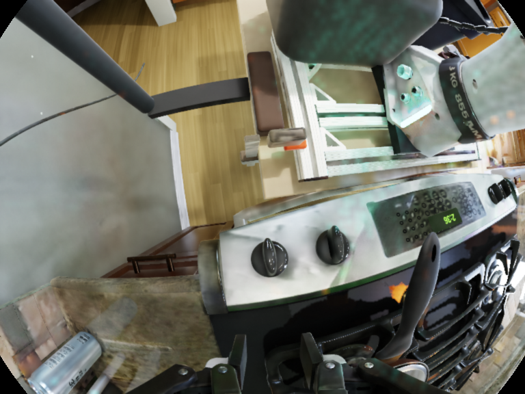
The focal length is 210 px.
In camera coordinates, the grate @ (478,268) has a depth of 22.8 cm.
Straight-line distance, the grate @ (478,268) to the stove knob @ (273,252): 39.6 cm.
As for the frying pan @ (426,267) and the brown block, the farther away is the brown block.
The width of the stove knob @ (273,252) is 4.6 cm.
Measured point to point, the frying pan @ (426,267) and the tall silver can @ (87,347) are 45.5 cm apart.
